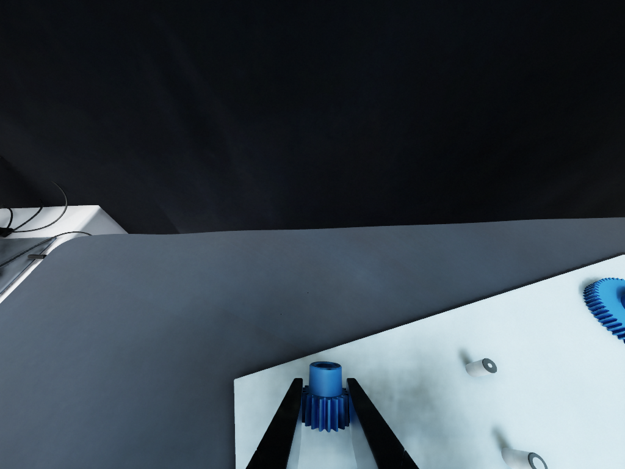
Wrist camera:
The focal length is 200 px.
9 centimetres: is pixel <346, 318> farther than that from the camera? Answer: Yes.
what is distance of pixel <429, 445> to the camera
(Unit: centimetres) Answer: 11.3 centimetres.
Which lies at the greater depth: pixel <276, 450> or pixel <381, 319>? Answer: Pixel <381, 319>.
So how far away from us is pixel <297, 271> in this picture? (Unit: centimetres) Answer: 19.4 centimetres.
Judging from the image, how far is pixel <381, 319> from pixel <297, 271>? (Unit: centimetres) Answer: 8.3 centimetres.
